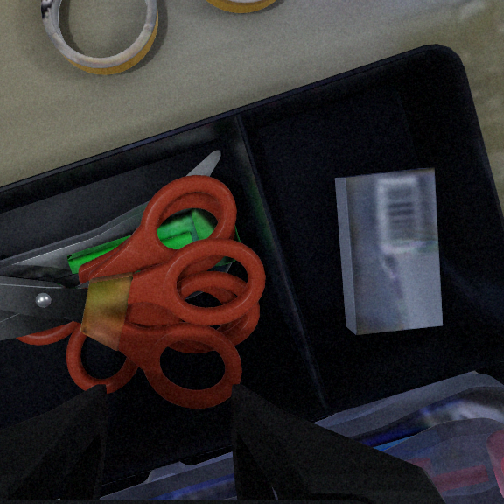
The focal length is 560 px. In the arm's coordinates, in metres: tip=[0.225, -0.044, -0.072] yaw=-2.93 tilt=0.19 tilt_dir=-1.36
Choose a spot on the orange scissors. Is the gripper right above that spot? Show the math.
Orange scissors: pixel (86, 307)
Going straight down, the gripper lands at: (169, 393)
Error right in the image ≈ -0.023 m
Error up in the image ≈ 0.027 m
Image right, in the arm's axes = (cos(yaw), sin(yaw)) = (cos(-2.93), sin(-2.93)) = (-0.978, -0.210)
Image up, in the arm's axes = (-sin(yaw), cos(yaw)) = (0.210, -0.978)
Move = error right · image right + error up · image up = -0.023 · (-0.978, -0.210) + 0.027 · (0.210, -0.978) = (0.028, -0.022) m
New position = tip + move = (0.225, -0.044) + (0.028, -0.022) = (0.253, -0.066) m
Length of the move = √(0.028² + (-0.022)²) = 0.036 m
Lined up (within 0.02 m)? 0.036 ≥ 0.02, so no
